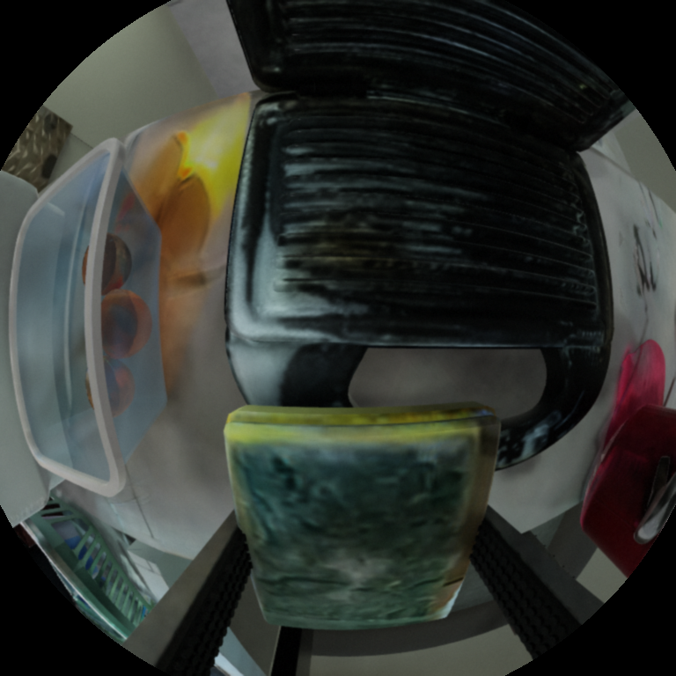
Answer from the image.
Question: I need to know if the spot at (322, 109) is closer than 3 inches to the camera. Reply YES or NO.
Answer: NO

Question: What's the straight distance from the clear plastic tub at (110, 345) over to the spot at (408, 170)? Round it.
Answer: 6 inches

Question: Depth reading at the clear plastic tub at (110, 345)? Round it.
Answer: 3 inches

